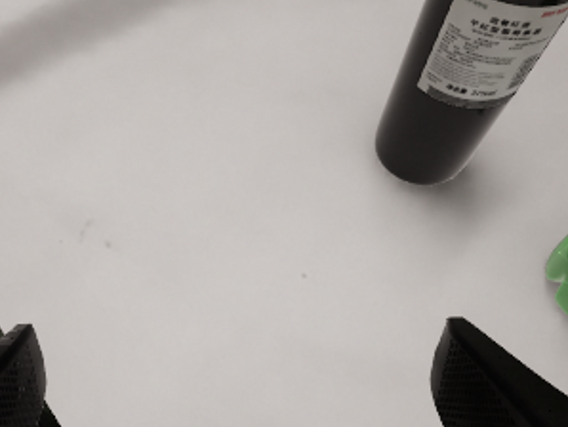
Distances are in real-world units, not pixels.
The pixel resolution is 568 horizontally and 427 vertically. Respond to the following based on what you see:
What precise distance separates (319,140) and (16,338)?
26.1cm

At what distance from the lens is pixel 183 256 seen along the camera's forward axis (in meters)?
0.293

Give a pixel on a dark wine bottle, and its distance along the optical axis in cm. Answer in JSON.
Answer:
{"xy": [450, 77], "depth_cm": 25.2}

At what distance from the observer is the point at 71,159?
0.320 meters

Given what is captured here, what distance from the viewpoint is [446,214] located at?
1.062ft

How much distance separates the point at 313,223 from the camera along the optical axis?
312 mm

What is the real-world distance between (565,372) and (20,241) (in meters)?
0.310

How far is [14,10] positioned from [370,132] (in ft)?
0.988

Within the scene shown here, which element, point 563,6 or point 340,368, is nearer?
point 563,6

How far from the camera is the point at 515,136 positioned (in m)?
0.360

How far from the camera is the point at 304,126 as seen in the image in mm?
349

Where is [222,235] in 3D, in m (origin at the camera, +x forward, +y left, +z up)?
(0.302, 0.039, -0.013)

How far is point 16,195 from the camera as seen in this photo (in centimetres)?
30.3

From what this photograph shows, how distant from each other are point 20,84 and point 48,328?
189 mm

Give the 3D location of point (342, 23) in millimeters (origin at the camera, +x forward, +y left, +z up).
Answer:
(404, -44, 152)

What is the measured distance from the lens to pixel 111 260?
288 mm
